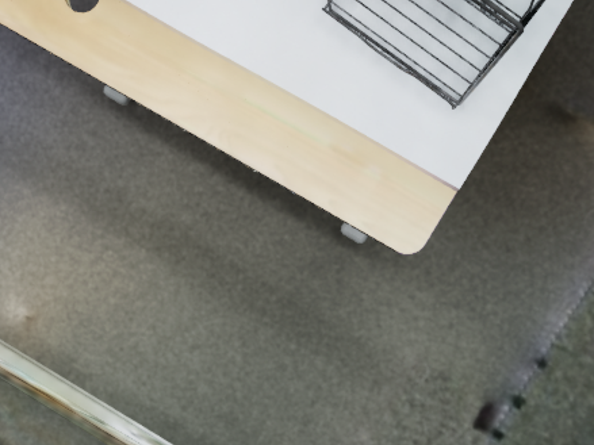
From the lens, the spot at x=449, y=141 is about 0.79 m away.
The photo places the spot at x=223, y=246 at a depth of 1.42 m.
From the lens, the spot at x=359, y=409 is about 1.37 m away.
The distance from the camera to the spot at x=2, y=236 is 1.46 m.
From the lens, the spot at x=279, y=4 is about 0.82 m away.
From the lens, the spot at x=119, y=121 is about 1.47 m away.
